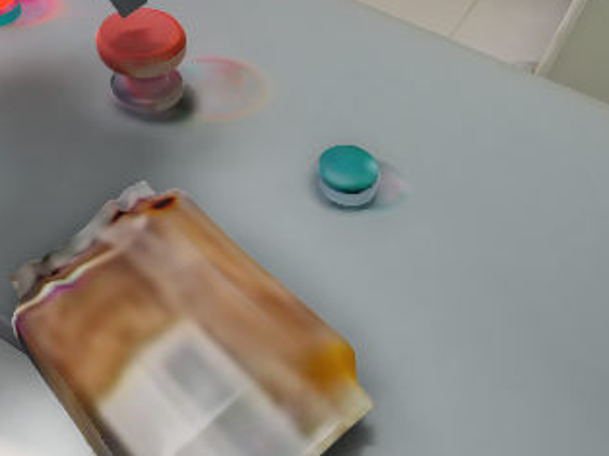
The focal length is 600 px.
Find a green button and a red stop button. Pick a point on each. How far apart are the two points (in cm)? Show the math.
Green button: pixel (348, 175), depth ≈ 23.9 cm
Red stop button: pixel (117, 43), depth ≈ 24.3 cm
Offset across the image ≈ 10.8 cm
Depth offset = 24.3 − 23.9 = 0.4 cm
Total distance = √(offset across the image² + depth offset²) = √(10.8² + 0.4²) = 10.8 cm
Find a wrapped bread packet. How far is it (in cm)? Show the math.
Pixel: (171, 371)
Edges: (87, 444), (265, 270)
Size in the image = √((265 − 87)² + (444 − 270)²) = 249 px
Real size ≈ 7.2 cm
Depth = focal length × real size ÷ size in the image = 600 × 7.2 ÷ 249 = 17.3 cm
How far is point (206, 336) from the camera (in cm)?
17.4
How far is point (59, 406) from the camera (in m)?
0.185
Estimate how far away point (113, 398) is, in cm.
16.4
